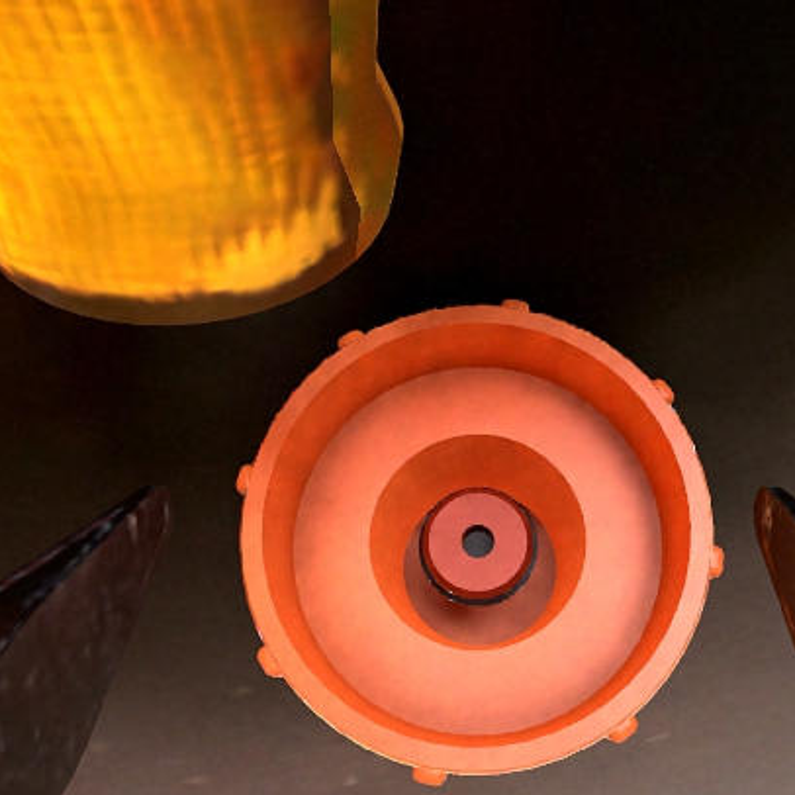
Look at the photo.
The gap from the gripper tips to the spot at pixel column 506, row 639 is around 0.039 metres.
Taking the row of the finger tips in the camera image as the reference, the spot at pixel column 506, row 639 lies below it.
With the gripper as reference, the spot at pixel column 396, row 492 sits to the left.
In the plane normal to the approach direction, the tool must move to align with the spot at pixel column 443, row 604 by 0.004 metres left and 0.034 metres down.
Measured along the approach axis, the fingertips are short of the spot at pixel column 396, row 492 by 0.006 metres.
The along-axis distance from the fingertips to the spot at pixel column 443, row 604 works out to 0.010 metres.
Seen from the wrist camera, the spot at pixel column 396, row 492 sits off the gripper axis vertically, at 0.007 metres down.
